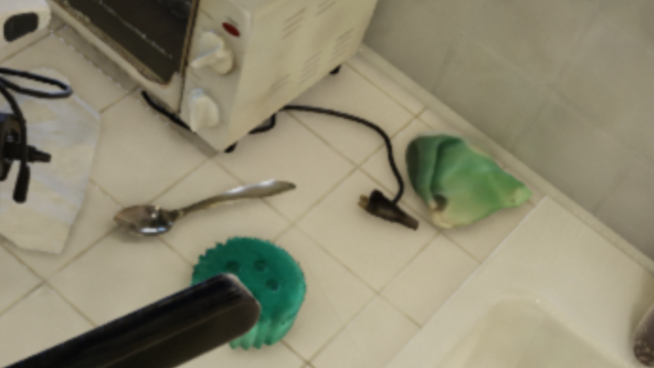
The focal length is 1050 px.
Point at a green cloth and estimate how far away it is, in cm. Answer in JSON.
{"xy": [475, 189], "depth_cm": 109.6}
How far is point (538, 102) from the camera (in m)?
1.09
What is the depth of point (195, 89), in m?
1.00
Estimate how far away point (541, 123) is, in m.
1.10
